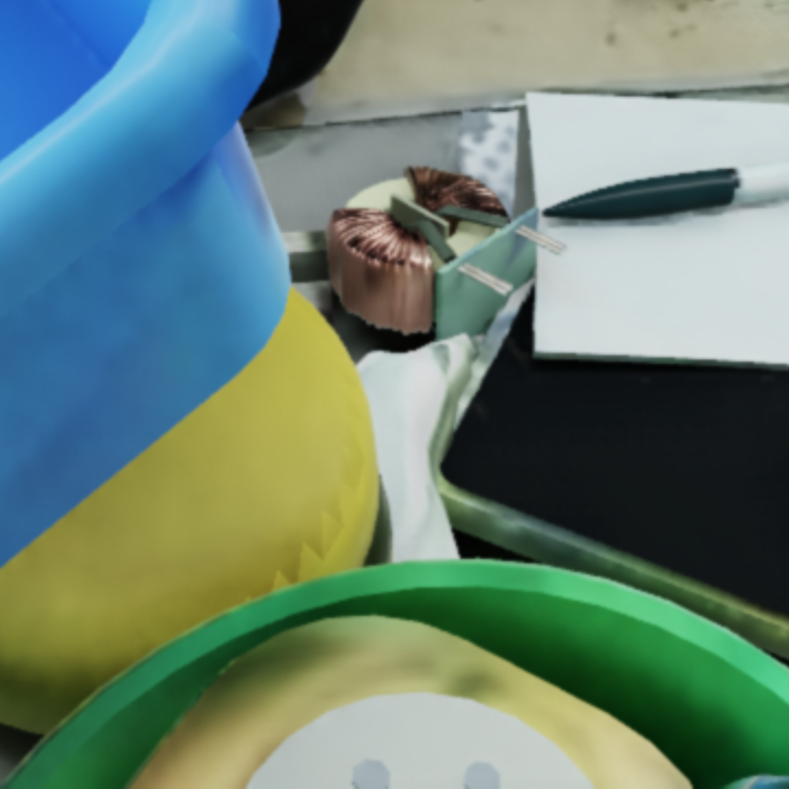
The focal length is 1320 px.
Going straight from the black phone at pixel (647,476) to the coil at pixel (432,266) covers 67 millimetres.
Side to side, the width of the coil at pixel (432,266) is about 44 millimetres.
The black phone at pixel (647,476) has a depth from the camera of 285 millimetres.
